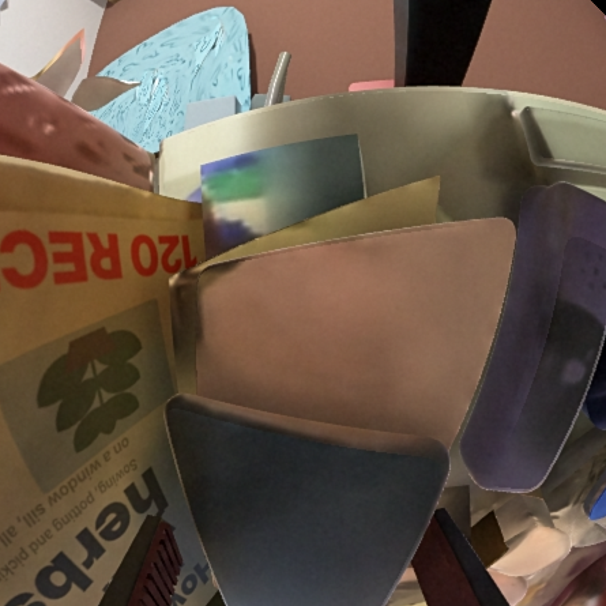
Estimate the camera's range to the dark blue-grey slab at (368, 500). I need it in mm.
about 53 mm

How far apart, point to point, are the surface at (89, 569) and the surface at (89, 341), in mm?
about 78 mm

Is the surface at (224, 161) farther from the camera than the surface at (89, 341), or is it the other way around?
the surface at (224, 161)

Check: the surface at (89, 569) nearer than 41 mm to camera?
nope

